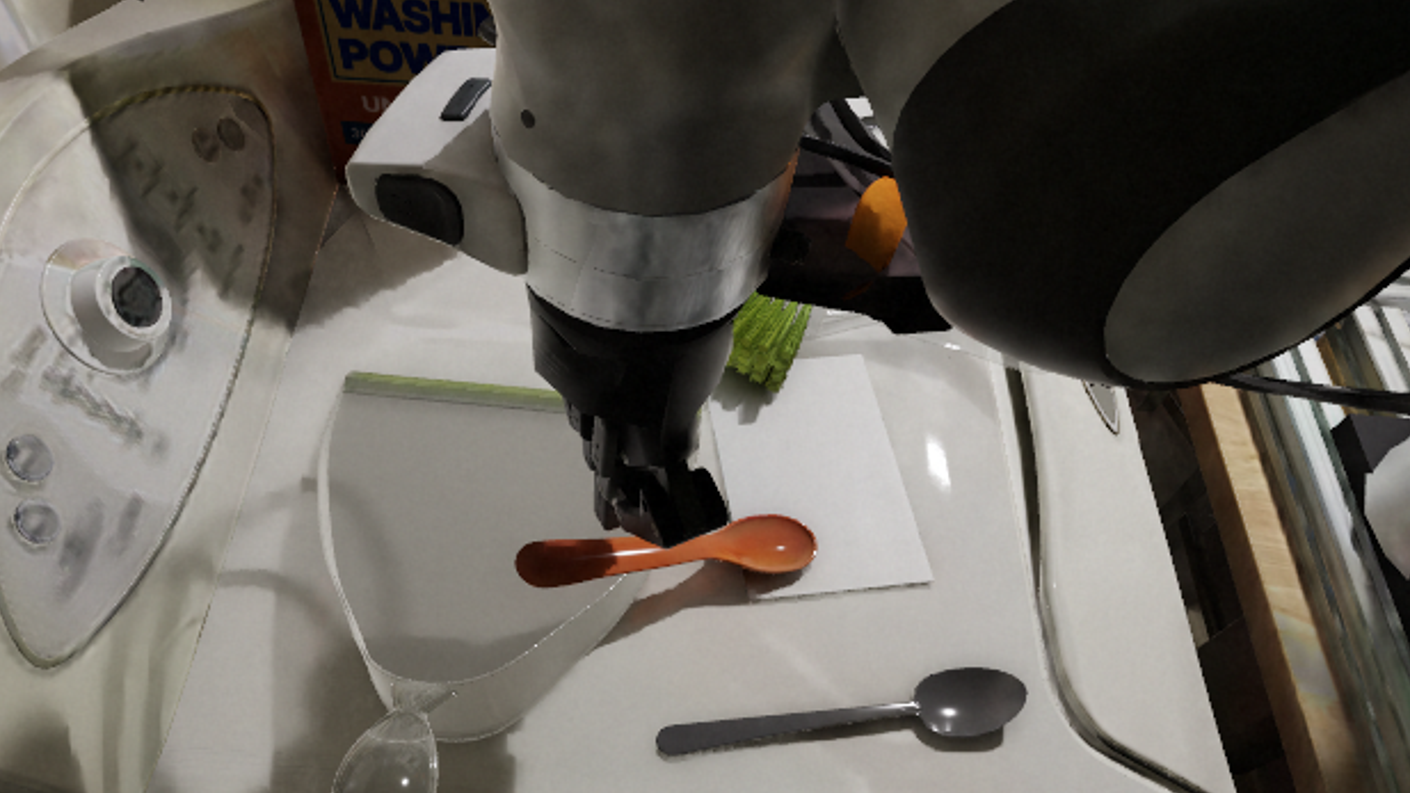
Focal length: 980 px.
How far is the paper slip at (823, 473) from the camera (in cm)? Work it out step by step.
Real size ~ 9.9 cm
Edges: (727, 494), (895, 459)
Apparent size = sqrt((895 - 727)**2 + (494 - 459)**2) = 172 px
Distance from the camera = focal length * real size / apparent size = 980 * 9.9 / 172 = 56.4 cm
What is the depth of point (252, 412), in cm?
55.0
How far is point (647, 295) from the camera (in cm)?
27.5
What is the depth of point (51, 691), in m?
0.413
